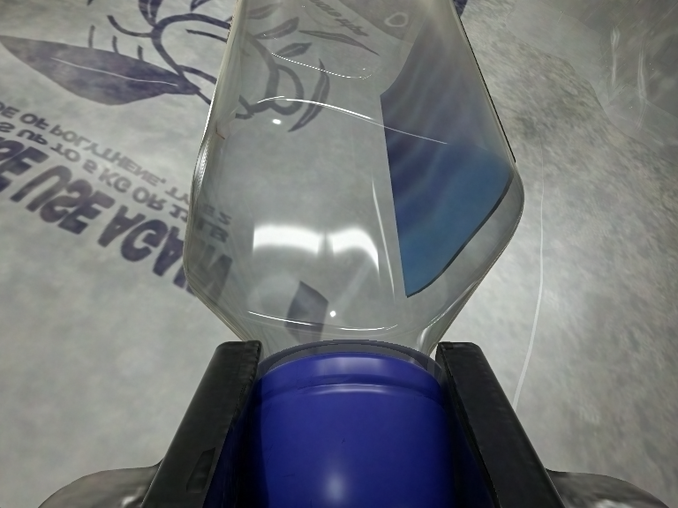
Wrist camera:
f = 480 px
<question>Please give distance of the clear bottle located at (x=354, y=202) from the spot at pixel (x=450, y=399). Use mm.</question>
<answer>31</answer>
<question>Please give distance of the spot at pixel (x=431, y=389) from the spot at pixel (x=235, y=397). Use mm.</question>
<answer>27</answer>
<question>Please give distance of the spot at pixel (x=264, y=389) from the spot at pixel (x=454, y=395). Use mm.</question>
<answer>26</answer>
<question>Please give distance of the spot at pixel (x=214, y=388) from the spot at pixel (x=277, y=424). Use mm.</question>
<answer>10</answer>
<question>Quick one: depth of the clear bottle located at (x=354, y=202)? Use mm.</question>
<answer>71</answer>
<question>How far away does the spot at pixel (x=277, y=424) sit from the point where this was shot? Use mm.</question>
<answer>62</answer>
<question>What's the distance from my viewpoint to the spot at pixel (x=235, y=397)? Use mm.</question>
<answer>61</answer>
